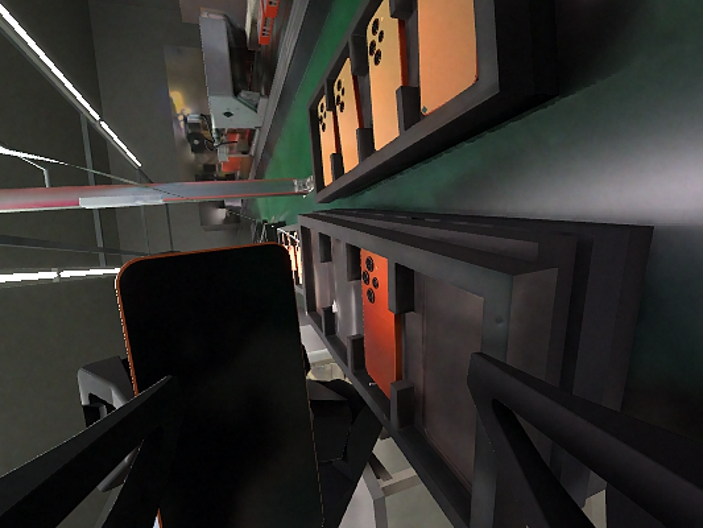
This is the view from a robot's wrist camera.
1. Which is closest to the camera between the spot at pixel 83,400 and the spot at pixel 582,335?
the spot at pixel 83,400
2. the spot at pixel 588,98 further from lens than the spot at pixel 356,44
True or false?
false
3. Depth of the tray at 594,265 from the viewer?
approximately 0.206 m
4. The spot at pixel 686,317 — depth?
approximately 0.221 m
